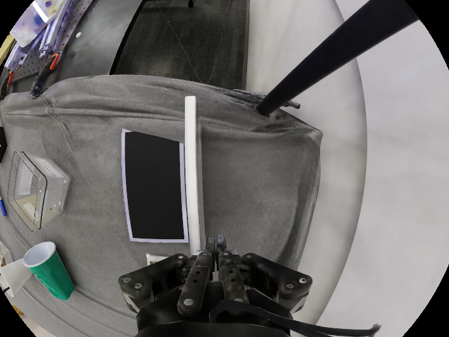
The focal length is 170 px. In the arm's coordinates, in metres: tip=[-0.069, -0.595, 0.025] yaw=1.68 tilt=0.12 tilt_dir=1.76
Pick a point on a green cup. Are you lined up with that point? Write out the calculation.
Green cup: at (54, 268)
Where the gripper would land: (209, 215)
Error right in the picture ≈ -0.328 m
Error up in the picture ≈ -0.125 m
Picture right, in the arm's axes = (cos(yaw), sin(yaw)) = (cos(1.68), sin(1.68)) = (-0.109, 0.994)
Picture up, in the arm's axes = (-sin(yaw), cos(yaw)) = (-0.994, -0.109)
Move = error right × picture right + error up × picture up = -0.328 × (-0.109, 0.994) + (-0.125) × (-0.994, -0.109) = (0.160, -0.312) m
Target = tip + move = (-0.069, -0.595) + (0.160, -0.312) = (0.091, -0.907) m
Distance to move = √(0.160² + (-0.312)²) = 0.351 m
Lined up (within 0.02 m)? 0.351 ≥ 0.02, so no
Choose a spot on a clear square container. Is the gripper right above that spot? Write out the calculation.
Clear square container: at (32, 197)
Where the gripper would land: (209, 215)
Error right in the picture ≈ -0.358 m
Error up in the picture ≈ 0.022 m
Picture right, in the arm's axes = (cos(yaw), sin(yaw)) = (cos(1.68), sin(1.68)) = (-0.109, 0.994)
Picture up, in the arm's axes = (-sin(yaw), cos(yaw)) = (-0.994, -0.109)
Move = error right × picture right + error up × picture up = -0.358 × (-0.109, 0.994) + 0.022 × (-0.994, -0.109) = (0.017, -0.358) m
Target = tip + move = (-0.069, -0.595) + (0.017, -0.358) = (-0.052, -0.953) m
Distance to move = √(0.017² + (-0.358)²) = 0.358 m
Lined up (within 0.02 m)? 0.358 ≥ 0.02, so no
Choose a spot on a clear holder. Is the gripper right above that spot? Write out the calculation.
Clear holder: at (54, 197)
Where the gripper would land: (209, 215)
Error right in the picture ≈ -0.268 m
Error up in the picture ≈ 0.030 m
Picture right, in the arm's axes = (cos(yaw), sin(yaw)) = (cos(1.68), sin(1.68)) = (-0.109, 0.994)
Picture up, in the arm's axes = (-sin(yaw), cos(yaw)) = (-0.994, -0.109)
Move = error right × picture right + error up × picture up = -0.268 × (-0.109, 0.994) + 0.030 × (-0.994, -0.109) = (-0.001, -0.270) m
Target = tip + move = (-0.069, -0.595) + (-0.001, -0.270) = (-0.070, -0.865) m
Distance to move = √((-0.001)² + (-0.270)²) = 0.270 m
Lined up (within 0.02 m)? 0.270 ≥ 0.02, so no
